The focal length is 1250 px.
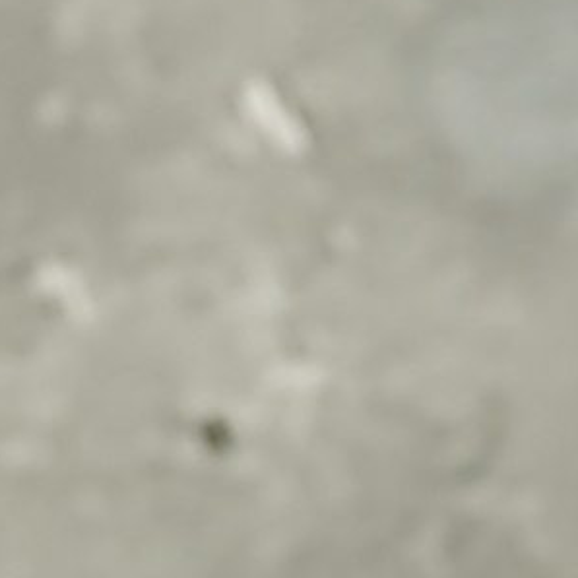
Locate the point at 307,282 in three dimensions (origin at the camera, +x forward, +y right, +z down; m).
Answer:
(0.173, 0.003, -0.001)

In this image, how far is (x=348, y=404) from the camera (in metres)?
0.171

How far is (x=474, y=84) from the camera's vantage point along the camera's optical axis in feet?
0.568

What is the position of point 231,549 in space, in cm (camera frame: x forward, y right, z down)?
(17.0, -0.8, 3.4)

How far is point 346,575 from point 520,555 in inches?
0.90

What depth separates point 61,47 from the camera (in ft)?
0.582

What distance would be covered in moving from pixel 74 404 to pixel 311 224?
0.040 metres

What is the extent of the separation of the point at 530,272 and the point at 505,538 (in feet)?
0.115

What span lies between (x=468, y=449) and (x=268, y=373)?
2.8 cm

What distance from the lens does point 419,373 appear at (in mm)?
171

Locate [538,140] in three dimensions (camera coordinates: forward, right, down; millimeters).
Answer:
(172, 34, -20)

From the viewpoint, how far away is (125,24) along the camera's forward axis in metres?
0.177

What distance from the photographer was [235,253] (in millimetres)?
174

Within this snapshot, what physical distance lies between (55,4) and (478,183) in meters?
0.066

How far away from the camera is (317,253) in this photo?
0.567ft

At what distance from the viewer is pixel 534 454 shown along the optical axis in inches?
6.65

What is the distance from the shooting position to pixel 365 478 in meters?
0.170
